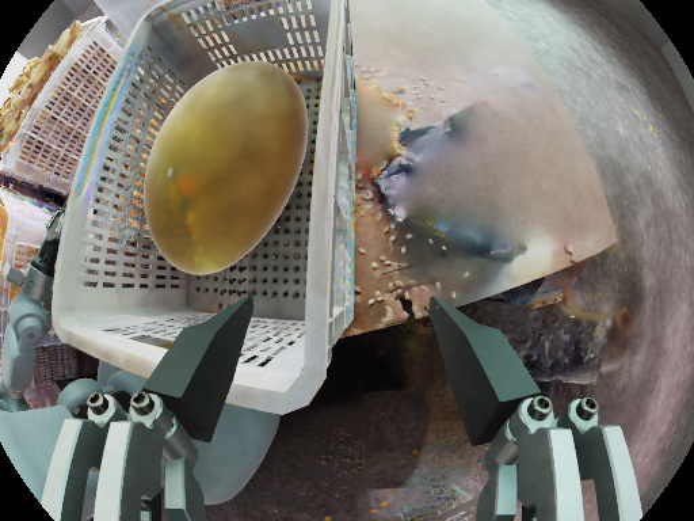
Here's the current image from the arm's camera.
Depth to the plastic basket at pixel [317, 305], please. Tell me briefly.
15.2cm from the camera.
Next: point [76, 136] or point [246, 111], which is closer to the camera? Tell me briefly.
Looks like point [246, 111].
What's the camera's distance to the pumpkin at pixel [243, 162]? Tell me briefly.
Estimated at 27.1cm.
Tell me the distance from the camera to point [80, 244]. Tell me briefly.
Estimated at 22.5cm.
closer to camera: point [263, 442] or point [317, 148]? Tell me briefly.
Closer: point [317, 148]
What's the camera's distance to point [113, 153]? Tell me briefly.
Looks like 26.5cm.
